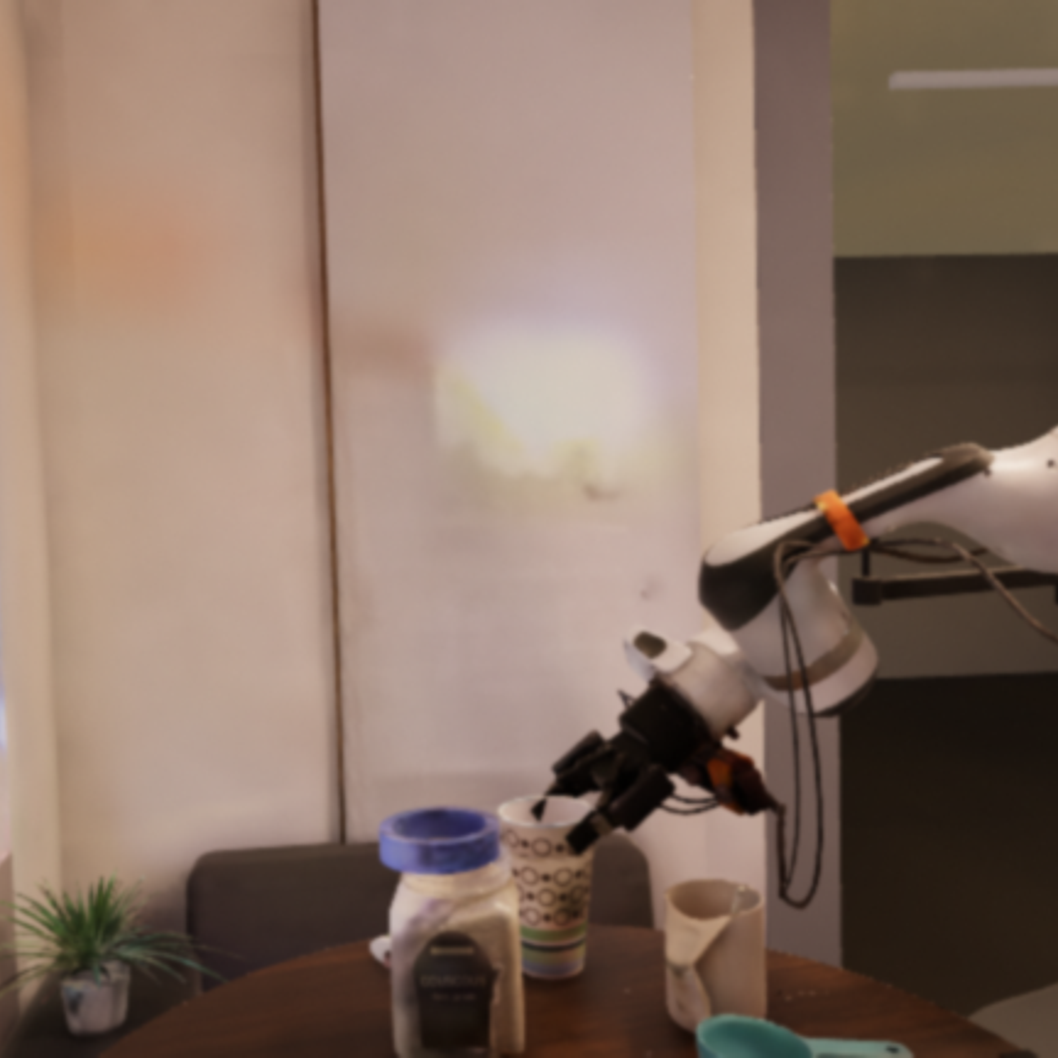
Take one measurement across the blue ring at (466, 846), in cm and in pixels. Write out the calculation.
Physical span ~ 9.4 cm
Edge pixels: (380, 840), (498, 840)
Span in the image = 498 - 380 = 118 px
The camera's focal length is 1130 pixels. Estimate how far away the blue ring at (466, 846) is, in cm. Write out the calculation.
Distance = focal length * physical span / span in the image = 1130 * 9.4 / 118 = 90.0 cm
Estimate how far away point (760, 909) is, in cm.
90.4
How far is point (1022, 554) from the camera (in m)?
0.91
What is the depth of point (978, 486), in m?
0.91
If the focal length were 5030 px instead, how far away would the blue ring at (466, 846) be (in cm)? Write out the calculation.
Distance = focal length * physical span / span in the image = 5030 * 9.4 / 118 = 400.7 cm
